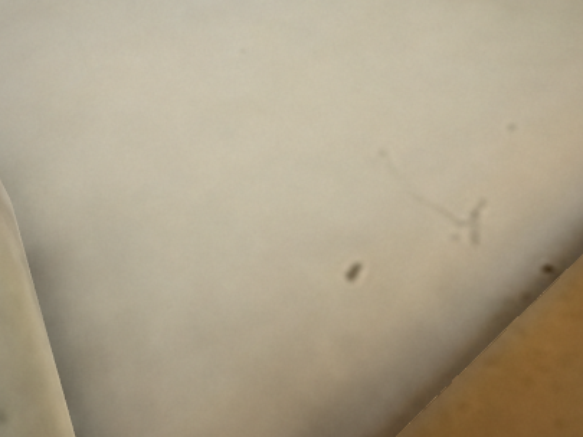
Depth check: which is nearer the camera, the point at (413, 59) or the point at (56, 380)?
The point at (56, 380)
I'm checking: the point at (140, 115) further than 700 mm from the camera? Yes or no?
No
Of the two, the point at (13, 338) and the point at (491, 137), which one is farther back?
The point at (491, 137)
